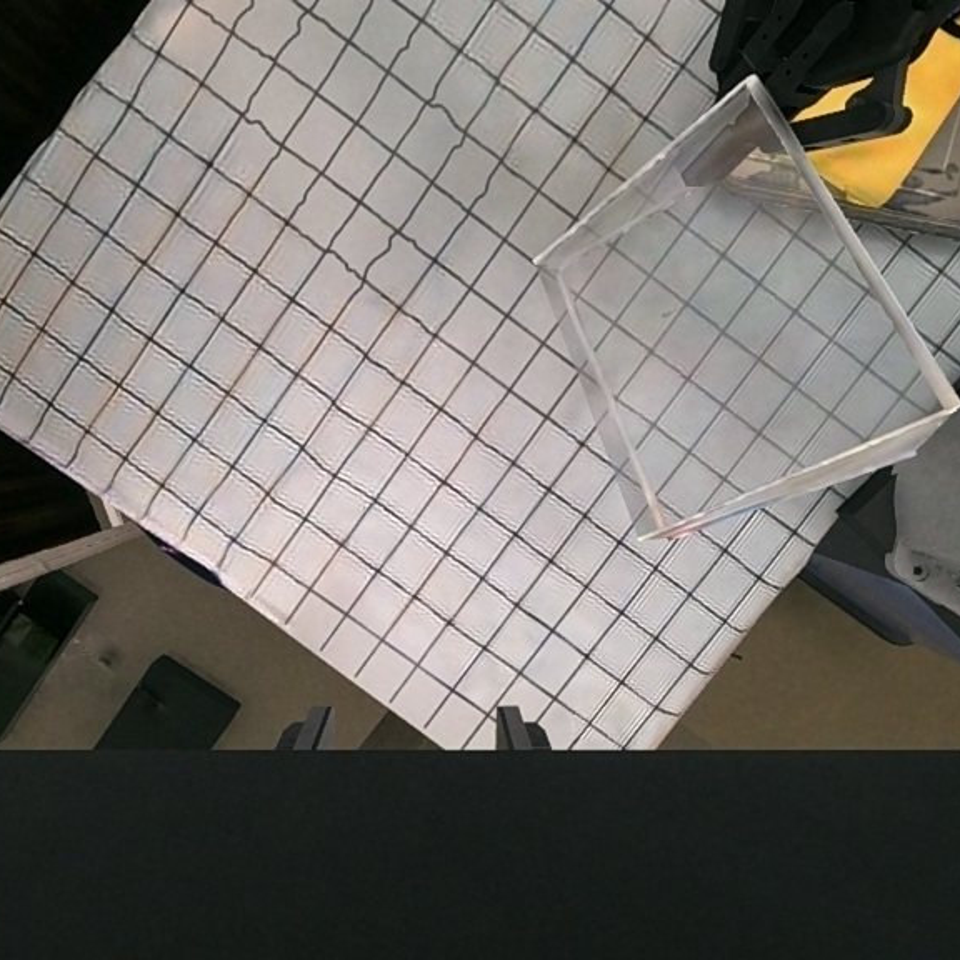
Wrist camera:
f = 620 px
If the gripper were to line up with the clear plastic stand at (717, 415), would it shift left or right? Relative to my fingers, the clear plastic stand at (717, 415) is on my right.
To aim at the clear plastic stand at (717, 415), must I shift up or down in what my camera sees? In image space, the end effector points at the clear plastic stand at (717, 415) after moving up.
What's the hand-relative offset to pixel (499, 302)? To land the fingertips on pixel (499, 302), translate the gripper 2.4 inches right, 7.6 inches up and 13.4 inches forward.
